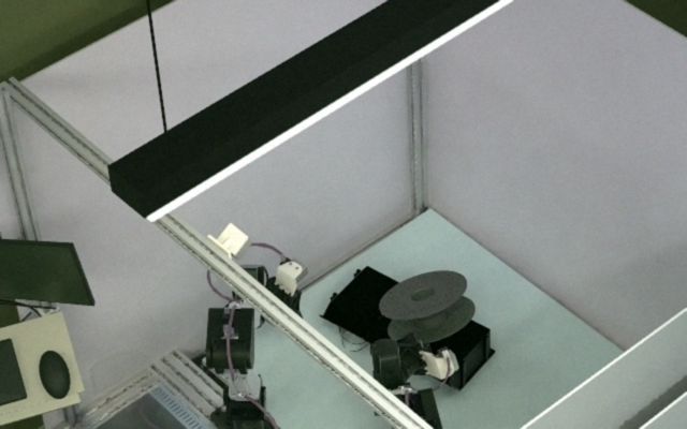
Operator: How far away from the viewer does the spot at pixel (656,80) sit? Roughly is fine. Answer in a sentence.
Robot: The z-distance from the camera to the spot at pixel (656,80) is 4.0 meters.
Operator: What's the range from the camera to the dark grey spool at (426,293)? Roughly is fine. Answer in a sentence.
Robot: The dark grey spool at (426,293) has a depth from the camera of 4.5 meters.
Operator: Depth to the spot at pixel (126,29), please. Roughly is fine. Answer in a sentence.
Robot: The distance from the camera to the spot at pixel (126,29) comes out to 4.0 meters.
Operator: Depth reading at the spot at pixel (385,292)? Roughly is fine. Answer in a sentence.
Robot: The distance from the camera to the spot at pixel (385,292) comes out to 4.6 meters.
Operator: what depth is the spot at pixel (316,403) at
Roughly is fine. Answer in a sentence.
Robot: The camera is separated from the spot at pixel (316,403) by 4.5 meters.
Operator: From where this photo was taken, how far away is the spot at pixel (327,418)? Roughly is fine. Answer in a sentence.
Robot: The spot at pixel (327,418) appears at a camera distance of 4.4 meters.
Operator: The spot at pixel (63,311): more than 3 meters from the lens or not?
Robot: Yep.
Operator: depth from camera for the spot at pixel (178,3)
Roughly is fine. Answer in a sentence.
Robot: The picture puts the spot at pixel (178,3) at a depth of 4.0 meters.
